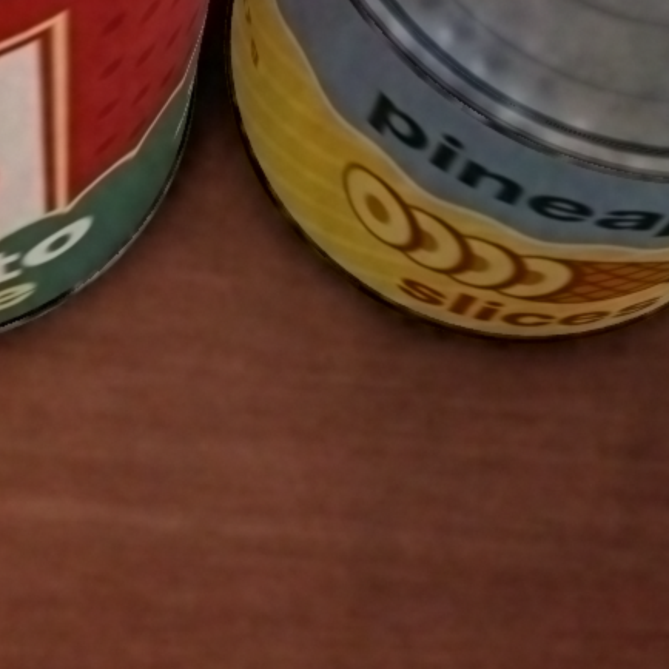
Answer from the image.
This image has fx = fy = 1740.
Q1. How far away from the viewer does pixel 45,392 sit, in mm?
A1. About 180 mm from the camera.

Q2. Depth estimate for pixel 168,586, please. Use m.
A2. Close to 0.177 m.

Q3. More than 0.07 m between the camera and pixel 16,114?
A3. Yes

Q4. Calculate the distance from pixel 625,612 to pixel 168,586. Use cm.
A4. They're about 4.8 cm apart.

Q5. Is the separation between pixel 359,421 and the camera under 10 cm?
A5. No

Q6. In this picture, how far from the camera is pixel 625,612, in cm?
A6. The depth is 18.3 cm.

